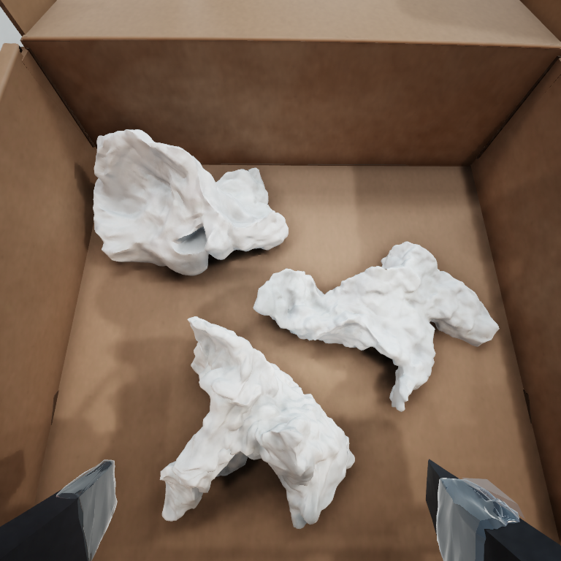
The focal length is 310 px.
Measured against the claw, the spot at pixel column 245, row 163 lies left.
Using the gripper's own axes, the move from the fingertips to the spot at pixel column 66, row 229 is 8.8 cm left, 6.2 cm up and 6.9 cm forward.
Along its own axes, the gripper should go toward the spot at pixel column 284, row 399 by 0.4 cm right and 0.3 cm up.
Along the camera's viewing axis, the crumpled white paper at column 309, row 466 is 8.5 cm out.
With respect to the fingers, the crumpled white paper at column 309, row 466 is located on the right.
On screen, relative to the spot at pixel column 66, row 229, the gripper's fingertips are lower.
